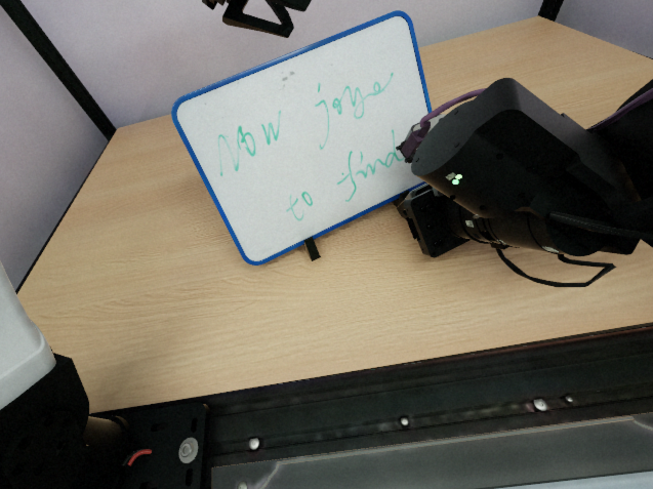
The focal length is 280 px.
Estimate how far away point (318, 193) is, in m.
0.353
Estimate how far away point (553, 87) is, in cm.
49.0
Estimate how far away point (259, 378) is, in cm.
29.0
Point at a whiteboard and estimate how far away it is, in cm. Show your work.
Position in the image: (302, 160)
Endpoints: (206, 186), (429, 96)
Apparent span = sqrt((429 - 206)^2 + (186 - 96)^2) = 240 px
Actual span ≈ 30.0 cm
Distance from the camera = focal length * actual span / apparent span = 280 * 30.0 / 240 = 35.0 cm
